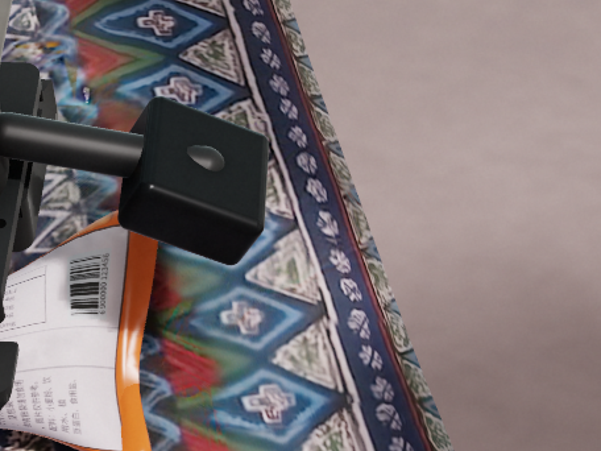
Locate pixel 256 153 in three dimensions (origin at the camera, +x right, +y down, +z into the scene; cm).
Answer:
(-1.4, -2.3, 54.6)

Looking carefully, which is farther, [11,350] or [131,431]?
[131,431]

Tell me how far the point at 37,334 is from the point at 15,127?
0.303 feet

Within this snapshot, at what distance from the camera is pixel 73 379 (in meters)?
0.592

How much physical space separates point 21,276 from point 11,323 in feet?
0.072

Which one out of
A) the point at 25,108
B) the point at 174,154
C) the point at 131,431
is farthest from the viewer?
the point at 131,431

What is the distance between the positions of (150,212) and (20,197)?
0.047 metres

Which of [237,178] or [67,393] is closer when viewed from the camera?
[237,178]

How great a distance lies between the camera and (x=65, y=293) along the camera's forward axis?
59.9 cm

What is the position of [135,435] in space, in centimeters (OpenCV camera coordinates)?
(-5.7, 7.3, 60.0)

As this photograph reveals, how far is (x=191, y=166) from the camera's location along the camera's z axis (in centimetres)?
52.9

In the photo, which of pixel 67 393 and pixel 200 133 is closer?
pixel 200 133

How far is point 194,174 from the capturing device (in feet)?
1.730

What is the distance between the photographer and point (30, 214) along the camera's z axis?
554mm

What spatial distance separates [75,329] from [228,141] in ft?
0.324

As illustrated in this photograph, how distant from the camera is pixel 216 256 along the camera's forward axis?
53.7cm

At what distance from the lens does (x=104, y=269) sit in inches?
24.12

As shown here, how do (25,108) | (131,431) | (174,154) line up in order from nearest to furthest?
(174,154), (25,108), (131,431)

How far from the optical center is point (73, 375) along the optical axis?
592 millimetres

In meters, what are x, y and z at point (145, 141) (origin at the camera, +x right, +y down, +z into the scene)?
(-0.047, -0.026, 0.529)

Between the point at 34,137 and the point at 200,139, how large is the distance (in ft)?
0.169

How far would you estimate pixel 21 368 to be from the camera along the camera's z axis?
58.1 cm
